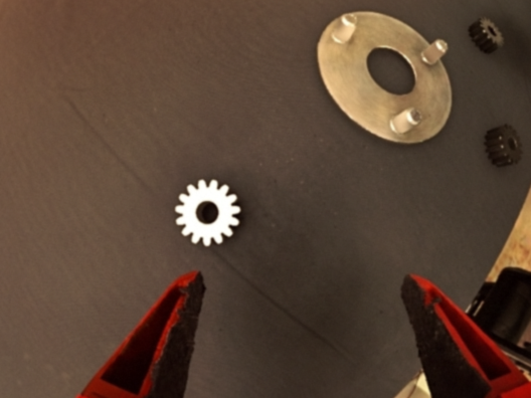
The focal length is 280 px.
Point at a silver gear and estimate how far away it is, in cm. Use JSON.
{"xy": [191, 221], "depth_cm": 17.1}
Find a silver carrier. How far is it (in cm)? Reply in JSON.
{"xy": [433, 96], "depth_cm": 20.9}
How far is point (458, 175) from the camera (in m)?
0.220
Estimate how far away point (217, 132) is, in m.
0.198
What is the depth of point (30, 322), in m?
0.178
